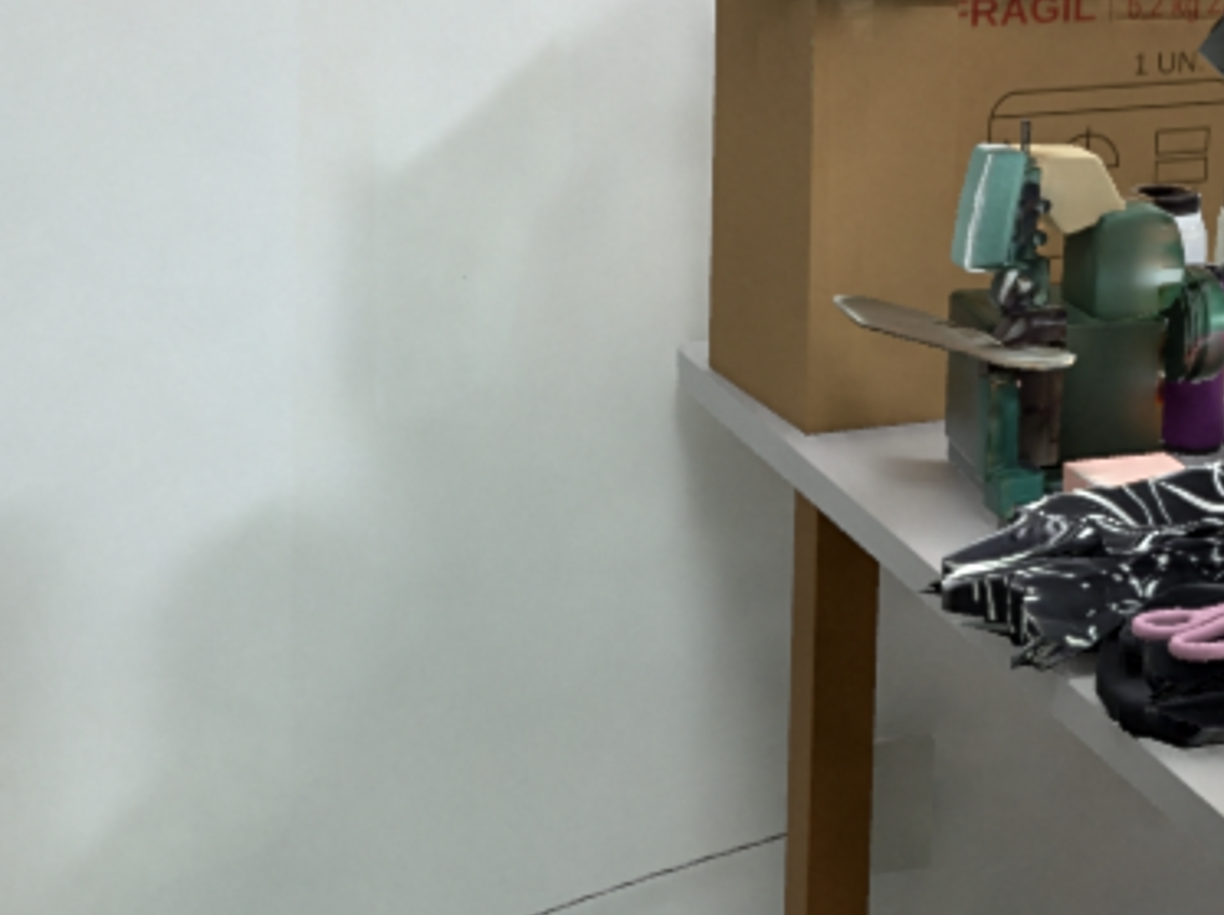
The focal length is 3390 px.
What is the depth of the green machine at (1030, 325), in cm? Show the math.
Real size ≈ 20.5 cm
Edge pixels: (945, 389), (1174, 219)
Apparent size = √((1174 - 945)² + (389 - 219)²) = 285 px
Distance = focal length · real size / apparent size = 3390 · 20.5 / 285 = 243.8 cm
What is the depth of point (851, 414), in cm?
245.2
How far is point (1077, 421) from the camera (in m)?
2.303
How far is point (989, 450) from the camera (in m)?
2.241
